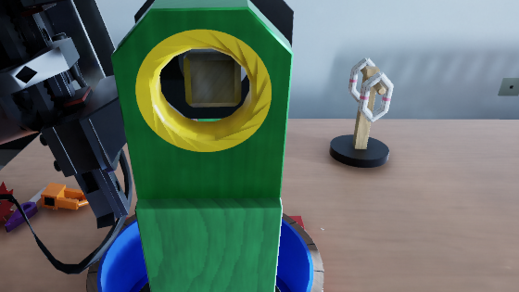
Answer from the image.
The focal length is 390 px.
Range to the white hexagonal ring at (365,110)?
Maybe 367 millimetres.
Is the breadth of the white hexagonal ring at (365,110) smaller than 10 millimetres?
No.
How long is it, the white hexagonal ring at (365,110)?
47 millimetres, roughly.
